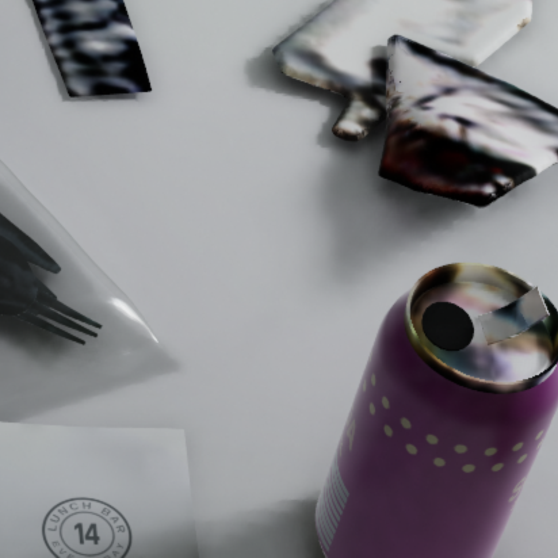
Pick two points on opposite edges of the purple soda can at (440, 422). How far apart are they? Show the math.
True size ≈ 6.4 cm
Edge pixels: (356, 392), (536, 456)
Size in the image = √((536 - 356)² + (456 - 392)²) = 191 px
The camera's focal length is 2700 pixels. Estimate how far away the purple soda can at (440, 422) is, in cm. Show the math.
Distance = focal length × true size / size in the image = 2700 × 6.4 / 191 = 90.5 cm
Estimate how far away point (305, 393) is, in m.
1.023
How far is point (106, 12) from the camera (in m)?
1.146
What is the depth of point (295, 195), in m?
1.097
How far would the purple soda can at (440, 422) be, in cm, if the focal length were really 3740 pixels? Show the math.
Distance = focal length × true size / size in the image = 3740 × 6.4 / 191 = 125.3 cm
